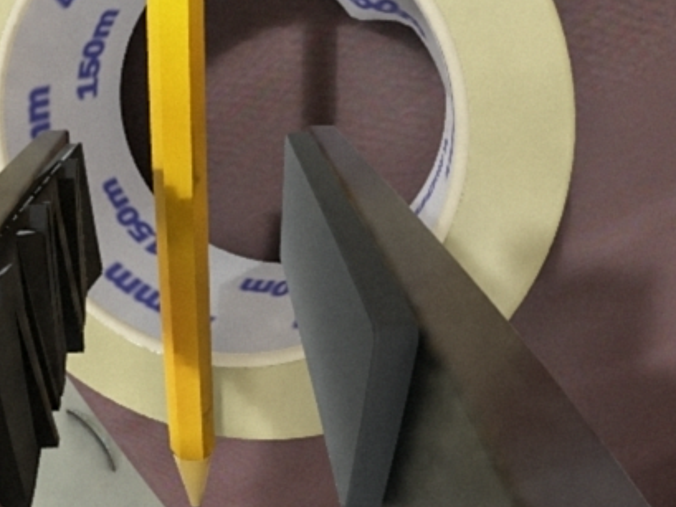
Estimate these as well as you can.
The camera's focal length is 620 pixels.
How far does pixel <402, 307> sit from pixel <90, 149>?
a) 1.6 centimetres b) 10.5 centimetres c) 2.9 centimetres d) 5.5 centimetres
b
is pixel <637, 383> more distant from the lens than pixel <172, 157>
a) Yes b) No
a
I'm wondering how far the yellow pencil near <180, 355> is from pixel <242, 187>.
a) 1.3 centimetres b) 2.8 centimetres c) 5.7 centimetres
c
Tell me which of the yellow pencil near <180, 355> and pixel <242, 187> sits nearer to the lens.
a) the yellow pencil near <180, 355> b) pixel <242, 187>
a
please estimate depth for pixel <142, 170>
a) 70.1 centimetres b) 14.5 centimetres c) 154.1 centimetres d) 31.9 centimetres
b
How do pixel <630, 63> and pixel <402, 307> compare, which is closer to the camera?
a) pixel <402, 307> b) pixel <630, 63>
a
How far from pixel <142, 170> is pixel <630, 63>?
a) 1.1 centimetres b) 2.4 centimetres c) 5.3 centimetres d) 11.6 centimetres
d
